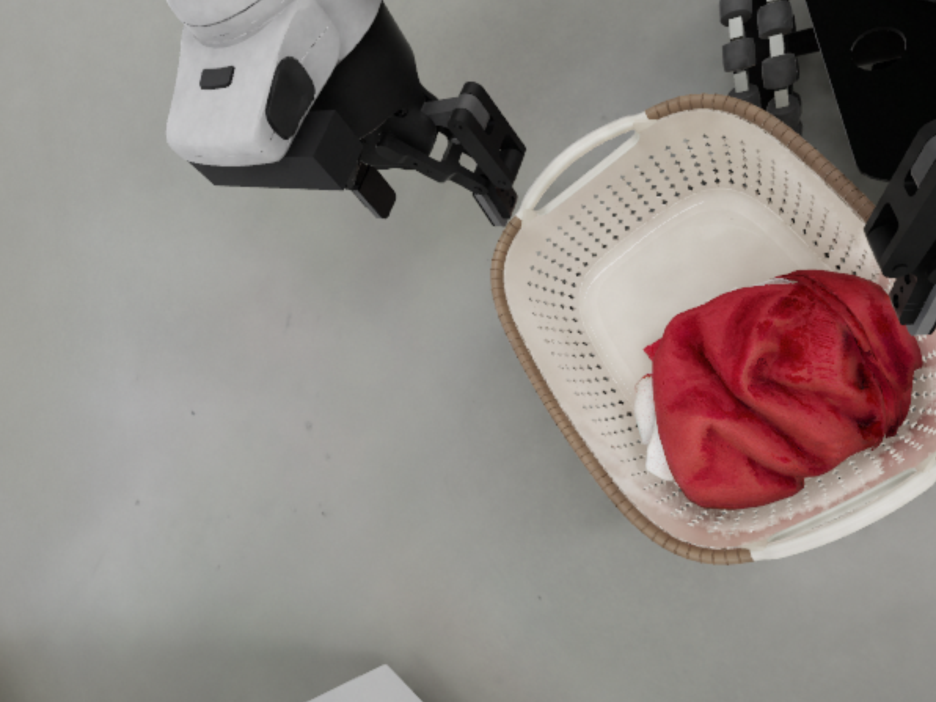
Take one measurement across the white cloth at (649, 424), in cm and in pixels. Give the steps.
Actual size ≈ 8.3 cm
Edges: (639, 378), (662, 478)
Size in the image = sqrt((662 - 639)^2 + (478 - 378)^2) = 103 px
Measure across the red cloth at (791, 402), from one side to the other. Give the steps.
Actual size ≈ 14.2 cm
Edges: (753, 285), (816, 475)
Size in the image = sqrt((816 - 753)^2 + (475 - 285)^2) = 200 px
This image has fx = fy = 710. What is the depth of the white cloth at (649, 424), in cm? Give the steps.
Distance from the camera = focal length * actual size / size in the image = 710 * 8.3 / 103 = 57.2 cm
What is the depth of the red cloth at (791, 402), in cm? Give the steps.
Distance from the camera = focal length * actual size / size in the image = 710 * 14.2 / 200 = 50.4 cm
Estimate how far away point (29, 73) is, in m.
1.257
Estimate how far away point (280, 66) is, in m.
0.298
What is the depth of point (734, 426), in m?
0.499
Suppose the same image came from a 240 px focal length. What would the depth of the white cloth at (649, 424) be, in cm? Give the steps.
Distance from the camera = focal length * actual size / size in the image = 240 * 8.3 / 103 = 19.3 cm
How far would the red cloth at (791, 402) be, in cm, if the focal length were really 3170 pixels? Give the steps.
Distance from the camera = focal length * actual size / size in the image = 3170 * 14.2 / 200 = 225.1 cm
